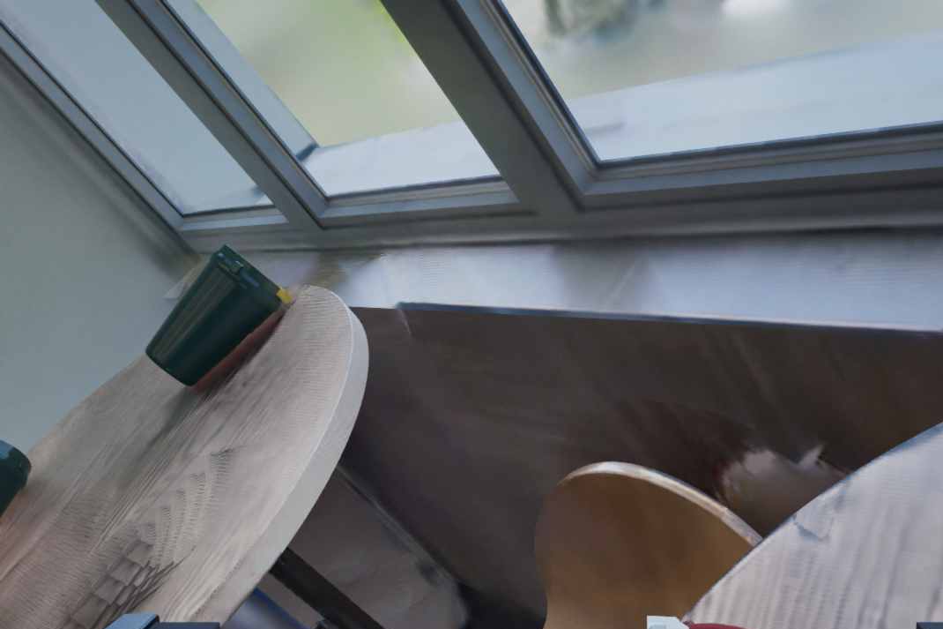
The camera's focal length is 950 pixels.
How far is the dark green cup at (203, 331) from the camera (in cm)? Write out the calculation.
Real size: about 11.4 cm
Edge pixels: (169, 374), (240, 286)
Size in pixels = sqrt((240 - 169)^2 + (374 - 286)^2) = 113 px
Depth = focal length * real size / size in pixels = 950 * 11.4 / 113 = 95.8 cm
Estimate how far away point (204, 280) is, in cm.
96.7
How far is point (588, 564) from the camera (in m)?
0.82
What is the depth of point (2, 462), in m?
1.00
